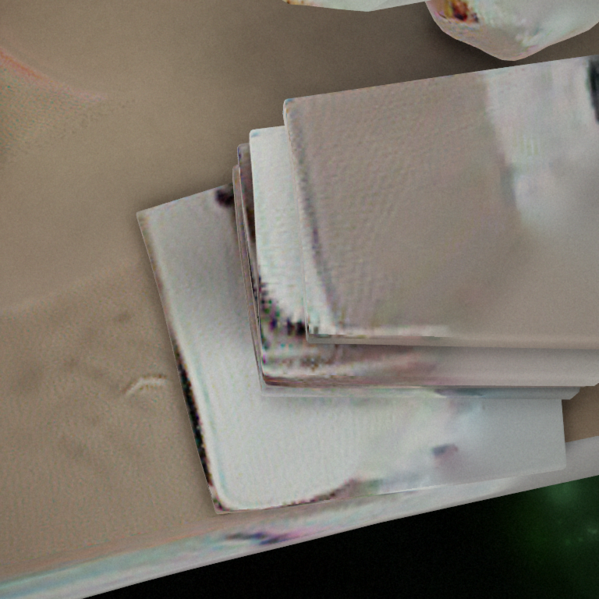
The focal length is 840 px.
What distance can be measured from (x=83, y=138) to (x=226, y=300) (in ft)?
0.413

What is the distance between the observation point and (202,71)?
47.3 cm

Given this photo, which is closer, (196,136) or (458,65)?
(196,136)

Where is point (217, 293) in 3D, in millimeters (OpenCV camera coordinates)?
(-40, -3, 407)

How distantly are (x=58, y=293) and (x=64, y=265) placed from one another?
0.016 m

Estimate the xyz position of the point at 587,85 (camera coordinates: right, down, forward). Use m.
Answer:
(0.143, -0.106, 0.415)

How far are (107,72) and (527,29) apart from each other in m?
0.230

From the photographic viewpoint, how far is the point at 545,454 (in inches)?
15.14

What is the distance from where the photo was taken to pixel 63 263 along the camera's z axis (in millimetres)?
416

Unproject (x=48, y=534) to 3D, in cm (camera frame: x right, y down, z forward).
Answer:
(-10.8, 10.1, 36.0)

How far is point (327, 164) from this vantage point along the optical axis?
0.385 m

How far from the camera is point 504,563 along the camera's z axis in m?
1.075

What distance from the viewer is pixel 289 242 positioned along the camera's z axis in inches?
14.93

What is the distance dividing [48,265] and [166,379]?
0.279 feet

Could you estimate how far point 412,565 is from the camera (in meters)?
1.066

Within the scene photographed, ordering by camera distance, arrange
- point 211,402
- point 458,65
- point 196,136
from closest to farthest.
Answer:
1. point 211,402
2. point 196,136
3. point 458,65

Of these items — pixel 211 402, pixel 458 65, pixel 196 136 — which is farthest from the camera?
pixel 458 65

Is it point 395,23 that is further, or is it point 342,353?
point 395,23

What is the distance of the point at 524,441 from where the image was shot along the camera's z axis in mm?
386

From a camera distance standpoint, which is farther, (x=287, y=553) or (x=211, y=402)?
(x=287, y=553)

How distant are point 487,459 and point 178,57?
0.914ft

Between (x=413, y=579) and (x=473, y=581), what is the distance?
3.00 inches

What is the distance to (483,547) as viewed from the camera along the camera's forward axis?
3.547 ft
